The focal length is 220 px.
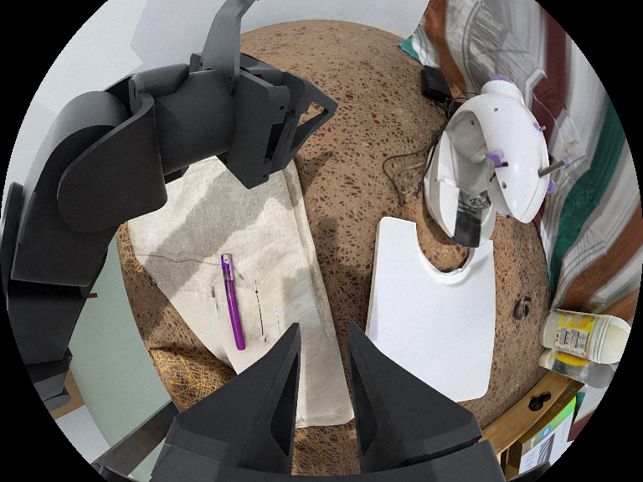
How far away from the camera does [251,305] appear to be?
0.282 metres

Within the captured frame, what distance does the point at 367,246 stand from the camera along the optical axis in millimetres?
294

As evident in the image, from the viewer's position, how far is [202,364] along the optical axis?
0.903 ft

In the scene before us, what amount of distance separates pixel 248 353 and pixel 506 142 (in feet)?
1.289

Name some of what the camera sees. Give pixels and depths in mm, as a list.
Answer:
- white bottle [554, 331]: 231 mm
- black box [429, 78]: 305 mm
- purple rod [226, 264]: 274 mm
- white mini sewing machine [512, 162]: 136 mm

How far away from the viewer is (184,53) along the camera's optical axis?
1.122 ft

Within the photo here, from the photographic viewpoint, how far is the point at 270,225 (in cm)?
29.4

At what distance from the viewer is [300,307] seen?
0.925 ft

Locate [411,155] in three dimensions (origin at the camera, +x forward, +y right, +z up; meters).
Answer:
(0.308, 0.140, 0.133)

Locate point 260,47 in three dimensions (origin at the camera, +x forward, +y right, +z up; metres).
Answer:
(0.338, -0.131, 0.419)

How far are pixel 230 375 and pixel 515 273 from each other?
0.507m

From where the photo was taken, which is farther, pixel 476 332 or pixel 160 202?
pixel 476 332

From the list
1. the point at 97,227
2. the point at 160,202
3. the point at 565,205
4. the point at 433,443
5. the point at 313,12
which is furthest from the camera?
the point at 313,12

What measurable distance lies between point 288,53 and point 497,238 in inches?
20.76

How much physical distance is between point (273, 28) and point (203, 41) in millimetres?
176

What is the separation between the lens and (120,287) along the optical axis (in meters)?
1.010

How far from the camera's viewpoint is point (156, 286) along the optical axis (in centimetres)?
28.8

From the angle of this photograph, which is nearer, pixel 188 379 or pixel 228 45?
pixel 228 45
